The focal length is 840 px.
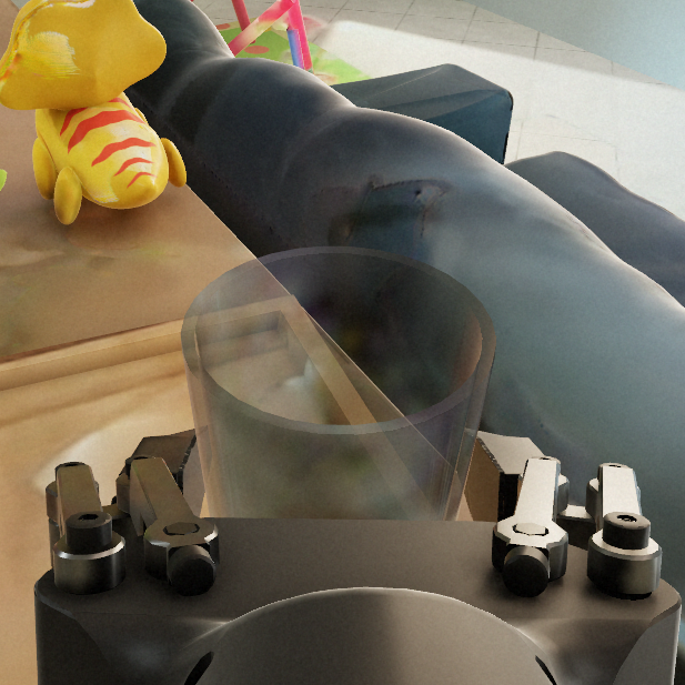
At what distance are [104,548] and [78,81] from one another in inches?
17.14

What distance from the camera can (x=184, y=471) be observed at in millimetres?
177

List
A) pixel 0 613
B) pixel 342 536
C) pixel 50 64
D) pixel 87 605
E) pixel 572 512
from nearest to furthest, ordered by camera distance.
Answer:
pixel 87 605
pixel 342 536
pixel 572 512
pixel 0 613
pixel 50 64

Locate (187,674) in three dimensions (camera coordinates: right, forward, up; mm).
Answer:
(-18, 97, -39)

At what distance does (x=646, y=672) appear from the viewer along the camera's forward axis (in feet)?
0.377

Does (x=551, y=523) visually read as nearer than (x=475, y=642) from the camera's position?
No

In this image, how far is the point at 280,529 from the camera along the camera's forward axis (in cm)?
14.0

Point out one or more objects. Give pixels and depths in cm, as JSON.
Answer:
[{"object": "drinking glass", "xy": [343, 413], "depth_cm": 24.3}, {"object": "yellow toy dinosaur", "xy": [44, 73], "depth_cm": 48.3}]

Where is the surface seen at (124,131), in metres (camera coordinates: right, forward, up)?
(-0.132, 0.504, 0.128)

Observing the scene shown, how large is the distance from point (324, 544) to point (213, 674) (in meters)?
0.047

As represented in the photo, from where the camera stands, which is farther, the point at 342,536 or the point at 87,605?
the point at 342,536

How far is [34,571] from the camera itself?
1.001 feet

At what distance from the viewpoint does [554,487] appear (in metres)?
0.145

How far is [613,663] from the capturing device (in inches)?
4.32

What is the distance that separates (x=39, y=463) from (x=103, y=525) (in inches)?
9.86

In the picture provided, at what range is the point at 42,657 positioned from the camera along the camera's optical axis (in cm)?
11.6

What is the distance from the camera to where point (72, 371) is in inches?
15.50
